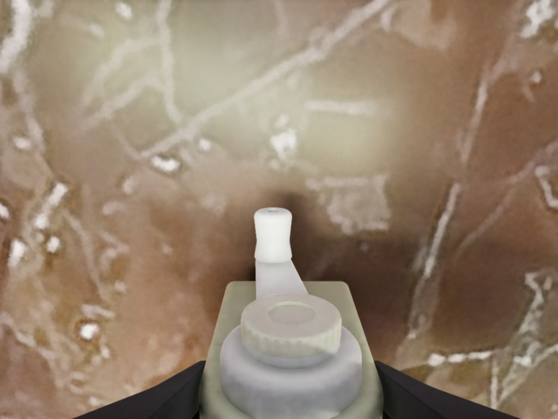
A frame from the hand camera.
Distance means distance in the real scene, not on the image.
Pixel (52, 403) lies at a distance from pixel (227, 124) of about 157 millimeters.
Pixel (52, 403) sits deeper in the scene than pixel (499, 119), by 35 millimeters.
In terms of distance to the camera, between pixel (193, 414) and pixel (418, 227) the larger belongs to pixel (418, 227).
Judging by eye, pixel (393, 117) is 181 millimeters from the camera.
